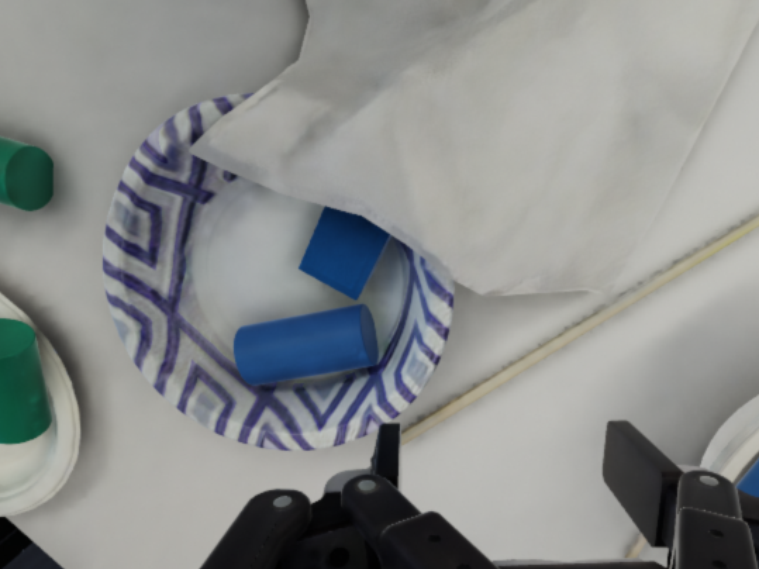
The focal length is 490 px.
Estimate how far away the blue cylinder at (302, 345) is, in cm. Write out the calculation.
Actual size: about 6.5 cm
Endpoints: (233, 357), (375, 333)
Size in the image = sqrt((375 - 233)^2 + (357 - 333)^2) = 144 px
Depth = focal length * actual size / size in the image = 490 * 6.5 / 144 = 22.1 cm
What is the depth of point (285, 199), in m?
0.226
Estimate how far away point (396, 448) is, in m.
0.139
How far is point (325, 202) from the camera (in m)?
0.181
